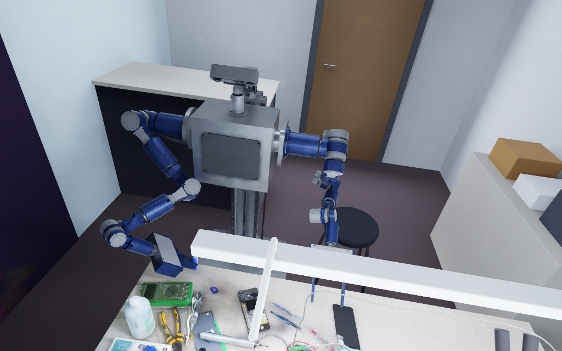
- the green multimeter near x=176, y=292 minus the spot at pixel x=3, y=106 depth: -0.4 meters
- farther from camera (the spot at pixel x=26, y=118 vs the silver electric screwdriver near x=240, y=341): the spot at pixel x=26, y=118
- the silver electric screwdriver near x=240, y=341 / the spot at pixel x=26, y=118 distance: 1.6 meters
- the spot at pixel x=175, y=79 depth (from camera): 2.3 meters
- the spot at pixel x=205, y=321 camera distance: 1.0 meters
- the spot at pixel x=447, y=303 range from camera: 2.1 meters
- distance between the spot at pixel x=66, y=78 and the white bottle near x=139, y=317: 1.7 meters
